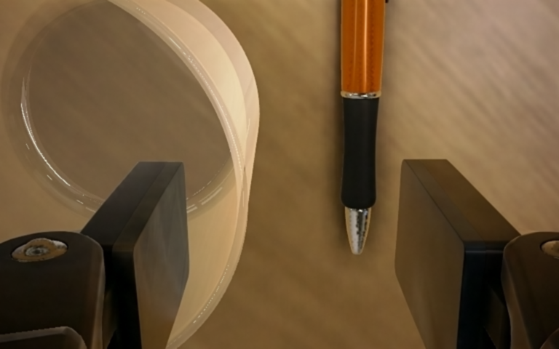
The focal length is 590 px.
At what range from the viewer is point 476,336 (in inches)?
2.73

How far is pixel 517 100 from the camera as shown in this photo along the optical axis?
0.192 meters

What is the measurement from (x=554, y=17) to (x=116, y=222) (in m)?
0.162

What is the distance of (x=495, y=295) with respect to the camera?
0.063 meters

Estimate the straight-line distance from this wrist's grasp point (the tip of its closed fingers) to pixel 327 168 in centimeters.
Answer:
9.3

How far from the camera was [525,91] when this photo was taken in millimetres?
191

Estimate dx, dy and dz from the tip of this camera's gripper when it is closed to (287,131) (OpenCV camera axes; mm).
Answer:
(0, -21, 88)

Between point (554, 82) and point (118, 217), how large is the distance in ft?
0.531

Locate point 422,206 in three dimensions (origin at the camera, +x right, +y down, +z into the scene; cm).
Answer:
(2.1, 0.5, 8.7)

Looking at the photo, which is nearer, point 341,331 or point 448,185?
point 448,185

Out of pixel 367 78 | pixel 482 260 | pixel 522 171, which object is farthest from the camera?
pixel 522 171

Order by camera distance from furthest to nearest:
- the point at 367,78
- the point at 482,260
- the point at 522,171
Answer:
1. the point at 522,171
2. the point at 367,78
3. the point at 482,260

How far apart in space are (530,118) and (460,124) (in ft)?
0.074

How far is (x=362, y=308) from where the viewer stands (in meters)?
0.213

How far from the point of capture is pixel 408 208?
9.7 centimetres

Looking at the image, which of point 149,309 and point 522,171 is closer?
point 149,309

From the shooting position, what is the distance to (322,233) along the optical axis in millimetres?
205

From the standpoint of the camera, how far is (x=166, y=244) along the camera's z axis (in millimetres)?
86

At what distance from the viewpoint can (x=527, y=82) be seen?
19.0cm

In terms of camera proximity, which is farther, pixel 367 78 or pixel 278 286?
pixel 278 286

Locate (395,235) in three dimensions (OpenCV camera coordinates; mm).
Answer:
(40, 21, 205)

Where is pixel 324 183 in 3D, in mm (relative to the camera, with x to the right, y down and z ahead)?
(15, 3, 200)

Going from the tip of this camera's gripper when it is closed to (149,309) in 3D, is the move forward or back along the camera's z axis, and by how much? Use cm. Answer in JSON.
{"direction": "back", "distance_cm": 3.2}

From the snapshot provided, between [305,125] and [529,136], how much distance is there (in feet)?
0.242

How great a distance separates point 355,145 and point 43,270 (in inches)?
5.45

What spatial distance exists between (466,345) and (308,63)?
13.1cm

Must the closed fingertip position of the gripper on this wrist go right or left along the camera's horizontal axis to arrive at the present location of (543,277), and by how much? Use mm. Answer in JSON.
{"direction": "right", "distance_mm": 21}
